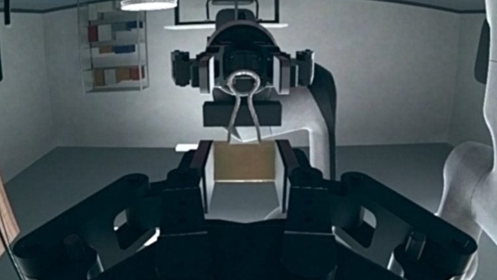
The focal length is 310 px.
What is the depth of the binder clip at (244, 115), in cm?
15.6
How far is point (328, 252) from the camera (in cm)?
6.0
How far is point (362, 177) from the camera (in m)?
0.11
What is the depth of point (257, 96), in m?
0.37
